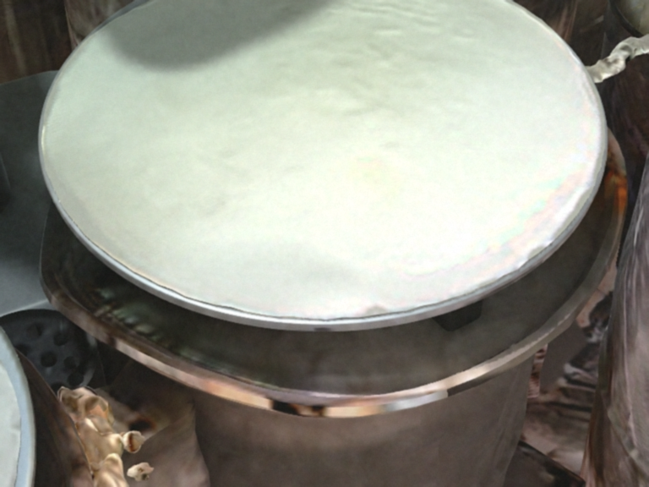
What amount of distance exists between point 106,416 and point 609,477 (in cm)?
69.8

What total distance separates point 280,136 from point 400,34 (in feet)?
0.48

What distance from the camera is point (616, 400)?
1200 mm

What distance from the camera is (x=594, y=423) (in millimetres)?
1312

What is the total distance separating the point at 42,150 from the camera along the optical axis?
0.79 meters

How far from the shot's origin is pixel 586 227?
2.764 ft

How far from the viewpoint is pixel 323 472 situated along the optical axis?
32.65 inches

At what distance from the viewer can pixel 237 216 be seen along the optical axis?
74.6cm

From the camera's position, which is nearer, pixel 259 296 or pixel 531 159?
pixel 259 296

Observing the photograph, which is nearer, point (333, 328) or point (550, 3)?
point (333, 328)

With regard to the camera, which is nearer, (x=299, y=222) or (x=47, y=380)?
(x=299, y=222)

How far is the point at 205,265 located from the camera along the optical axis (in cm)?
71.6

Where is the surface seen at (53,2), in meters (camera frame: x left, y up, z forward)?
(0.456, 0.405, 1.947)

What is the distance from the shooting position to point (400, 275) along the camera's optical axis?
71.1cm

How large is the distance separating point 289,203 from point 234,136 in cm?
7.7

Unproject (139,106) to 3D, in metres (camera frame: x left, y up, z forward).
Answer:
(0.132, 0.098, 0.823)

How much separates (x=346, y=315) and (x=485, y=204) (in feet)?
0.43

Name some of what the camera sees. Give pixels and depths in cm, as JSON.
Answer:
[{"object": "round off-white flatbread", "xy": [335, 112], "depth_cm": 81.9}, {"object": "round disc", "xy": [454, 305], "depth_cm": 69.9}]
